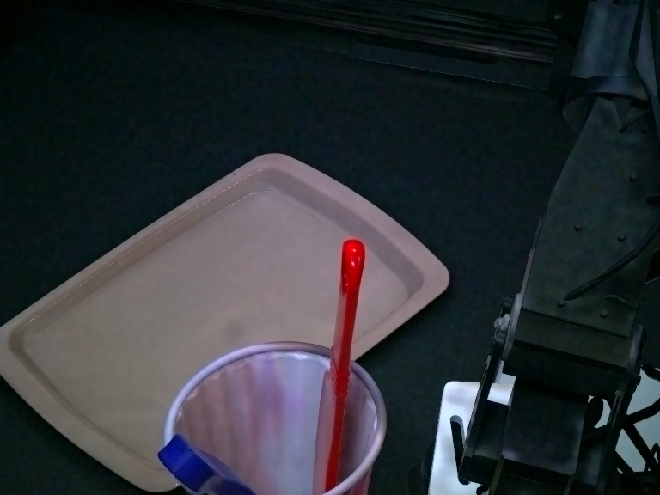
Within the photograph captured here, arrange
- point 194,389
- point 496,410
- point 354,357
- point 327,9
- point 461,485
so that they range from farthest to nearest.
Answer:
point 327,9, point 354,357, point 194,389, point 461,485, point 496,410

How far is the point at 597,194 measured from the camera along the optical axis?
93.9 cm

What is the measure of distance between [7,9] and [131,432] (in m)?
0.34

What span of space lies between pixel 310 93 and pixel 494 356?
53.8 cm

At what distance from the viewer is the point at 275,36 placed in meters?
1.49

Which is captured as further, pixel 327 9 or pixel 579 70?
pixel 327 9

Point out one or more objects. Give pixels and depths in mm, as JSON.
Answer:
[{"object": "blue utensil", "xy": [197, 473], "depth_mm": 1050}]

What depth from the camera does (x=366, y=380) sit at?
113.4 centimetres

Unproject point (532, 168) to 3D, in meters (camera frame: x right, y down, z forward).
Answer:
(0.115, -0.045, 1.398)

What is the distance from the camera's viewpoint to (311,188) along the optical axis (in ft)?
4.50

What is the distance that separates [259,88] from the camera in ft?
4.76

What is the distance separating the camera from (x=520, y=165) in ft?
4.59

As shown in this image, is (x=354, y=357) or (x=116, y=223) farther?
(x=116, y=223)

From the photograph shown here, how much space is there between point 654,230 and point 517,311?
6.0cm

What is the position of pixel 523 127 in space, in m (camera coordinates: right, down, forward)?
(0.112, -0.069, 1.422)

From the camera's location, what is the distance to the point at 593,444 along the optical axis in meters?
0.96

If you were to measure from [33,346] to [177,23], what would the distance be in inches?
10.88

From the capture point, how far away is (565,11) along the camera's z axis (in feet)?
4.70
